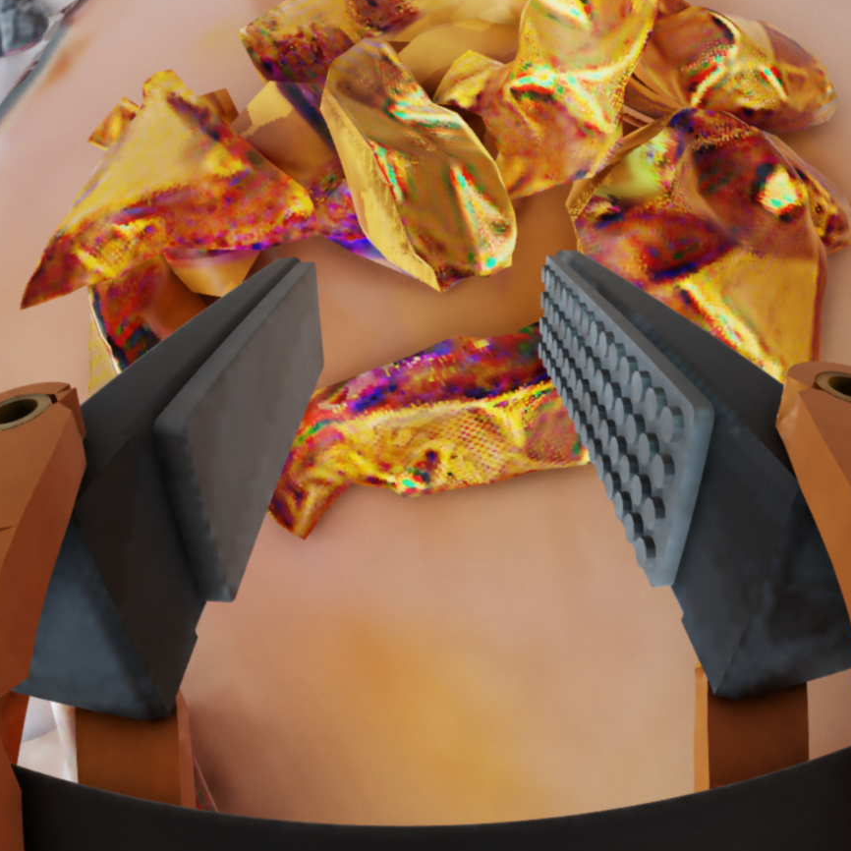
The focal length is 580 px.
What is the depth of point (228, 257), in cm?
17.9
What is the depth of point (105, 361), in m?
0.167
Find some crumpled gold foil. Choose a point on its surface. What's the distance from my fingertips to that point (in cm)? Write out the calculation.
Where the fingertips would meet: at (429, 309), depth ≈ 10.6 cm
Crumpled gold foil: at (439, 167), depth ≈ 13.6 cm
Forward = object depth - fingertip depth = 13.6 - 10.6 = 3.0 cm
Right of the fingertips ≈ 0.2 cm
Down from the fingertips ≈ -3.9 cm
Straight-line distance = √(forward² + right² + down²) = √(3.0² + 0.2² + (-3.9)²) = 4.9 cm
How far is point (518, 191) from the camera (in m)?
0.150
